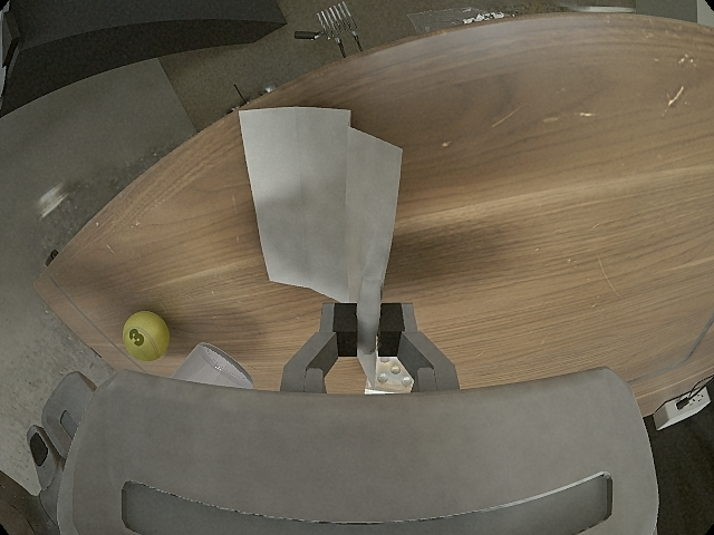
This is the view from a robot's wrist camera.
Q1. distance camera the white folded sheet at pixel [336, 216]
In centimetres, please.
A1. 18.6

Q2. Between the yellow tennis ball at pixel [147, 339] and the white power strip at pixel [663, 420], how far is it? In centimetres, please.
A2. 94.9

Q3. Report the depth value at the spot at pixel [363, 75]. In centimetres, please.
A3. 14.0

